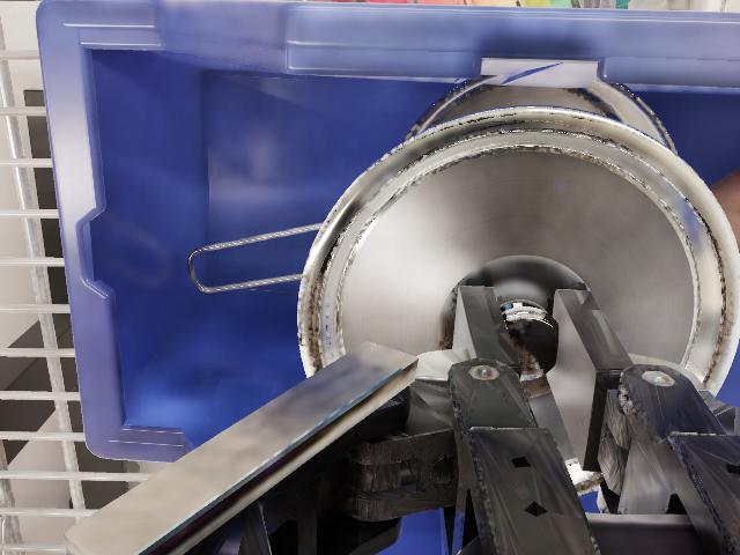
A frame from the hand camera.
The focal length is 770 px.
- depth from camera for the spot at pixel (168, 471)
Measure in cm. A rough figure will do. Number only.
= 9
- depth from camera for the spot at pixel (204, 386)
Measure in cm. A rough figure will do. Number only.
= 25
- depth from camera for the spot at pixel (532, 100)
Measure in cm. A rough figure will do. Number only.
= 27
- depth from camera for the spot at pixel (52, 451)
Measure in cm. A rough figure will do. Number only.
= 118
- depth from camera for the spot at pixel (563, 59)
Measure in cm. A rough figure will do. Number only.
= 14
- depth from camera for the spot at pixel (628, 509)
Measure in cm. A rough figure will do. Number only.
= 12
